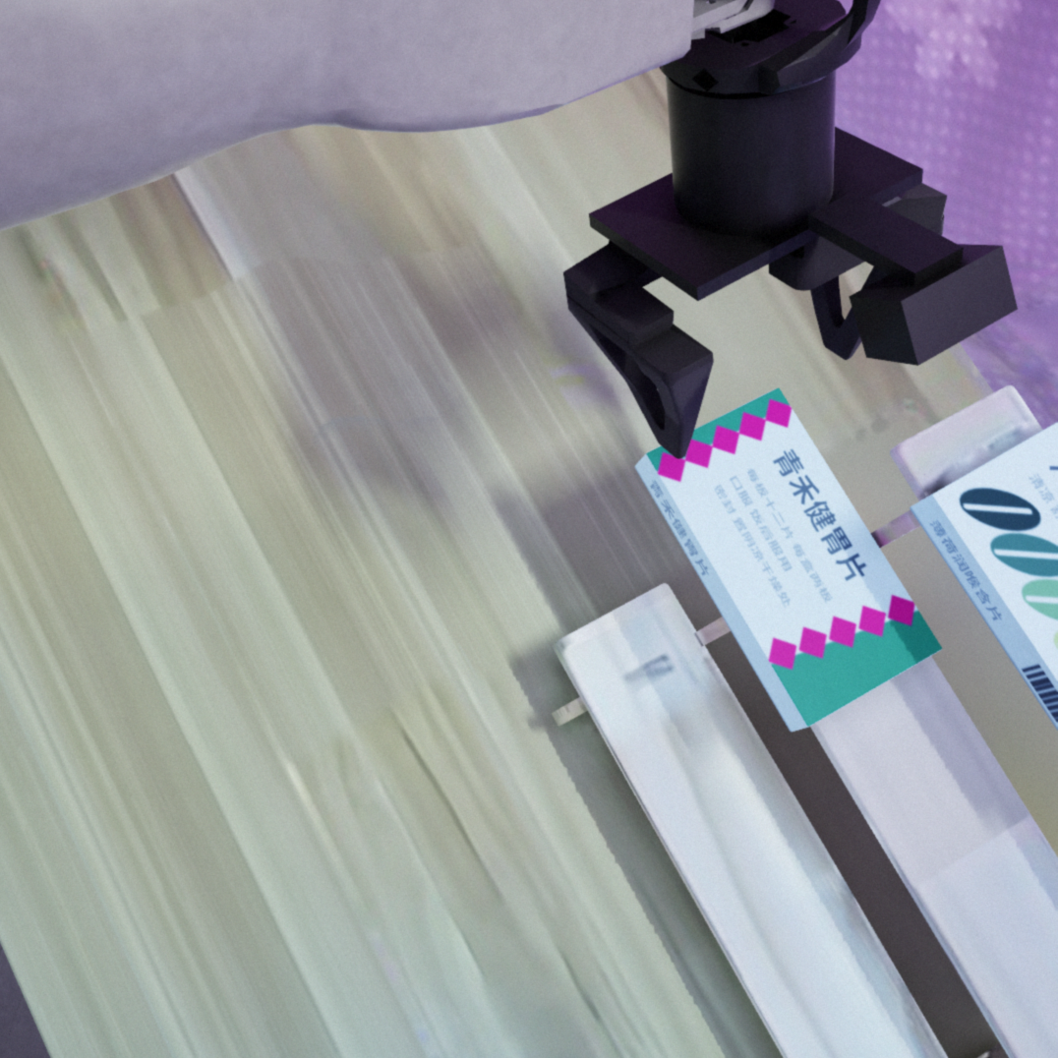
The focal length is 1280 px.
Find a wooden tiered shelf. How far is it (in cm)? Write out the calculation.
Pixel: (718, 787)
Edge pixels: (711, 932), (989, 747)
Span in pixels = √((989 - 711)² + (932 - 747)²) = 334 px
Physical span ≈ 14.9 cm
Distance from the camera = focal length · physical span / span in pixels = 1280 · 14.9 / 334 = 57.1 cm
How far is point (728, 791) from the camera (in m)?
0.607
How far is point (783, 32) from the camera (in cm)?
42.2
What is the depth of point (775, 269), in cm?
47.7
